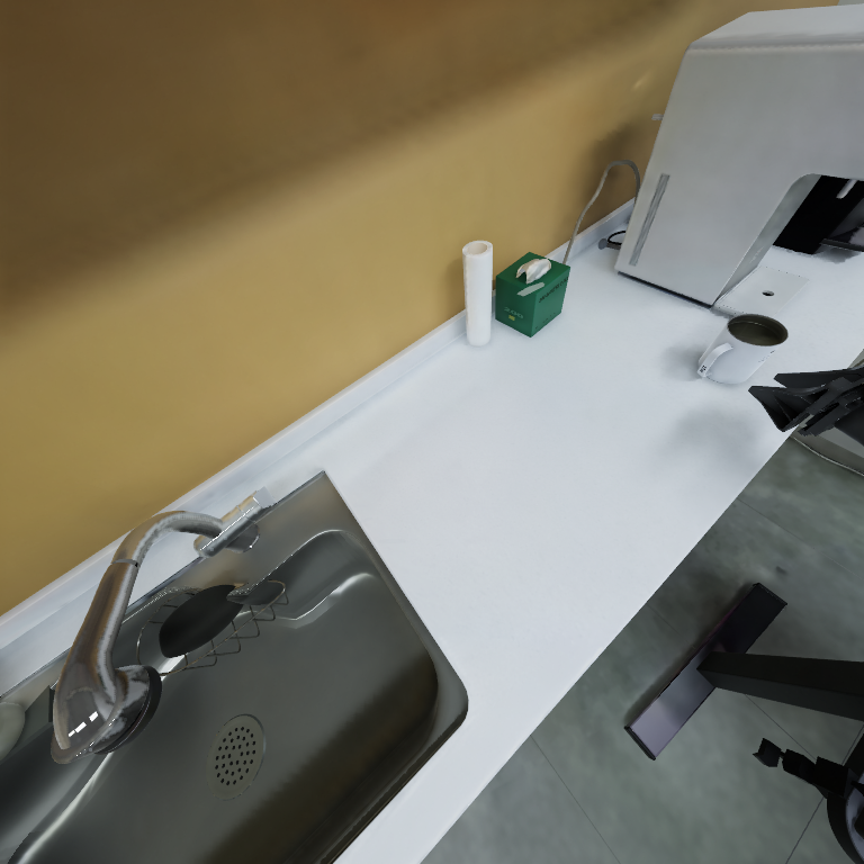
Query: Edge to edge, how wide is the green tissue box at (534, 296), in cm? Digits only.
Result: 17.2
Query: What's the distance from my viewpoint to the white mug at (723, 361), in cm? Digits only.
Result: 56.2
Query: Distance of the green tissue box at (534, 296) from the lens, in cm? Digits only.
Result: 65.1
